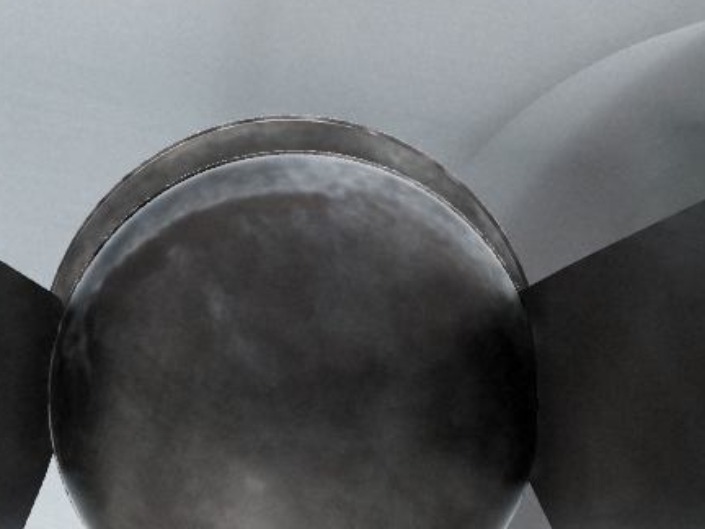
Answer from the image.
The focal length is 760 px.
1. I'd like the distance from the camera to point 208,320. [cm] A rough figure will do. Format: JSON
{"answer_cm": 6}
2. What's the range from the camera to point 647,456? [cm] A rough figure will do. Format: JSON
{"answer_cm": 5}
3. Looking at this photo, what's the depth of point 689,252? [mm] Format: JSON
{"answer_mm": 49}
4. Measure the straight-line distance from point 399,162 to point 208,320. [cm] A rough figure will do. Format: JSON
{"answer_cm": 4}
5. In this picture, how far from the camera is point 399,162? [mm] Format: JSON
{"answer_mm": 90}
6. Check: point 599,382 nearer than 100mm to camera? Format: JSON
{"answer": true}
